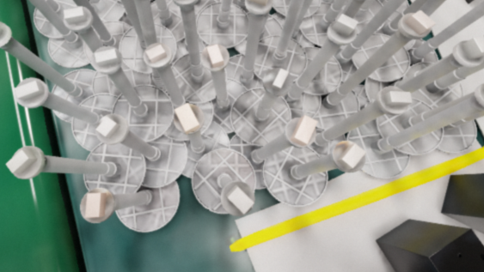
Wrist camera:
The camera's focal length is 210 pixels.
Before I do anything, I need to know how wide the gray stand at (235,178) is. Report lengths in centimetres. Tell me briefly.
The width of the gray stand at (235,178) is 9.6 centimetres.
What is the depth value of the gray stand at (235,178), in centimetres? Tell me briefly.
The distance between the lens and the gray stand at (235,178) is 31.0 centimetres.
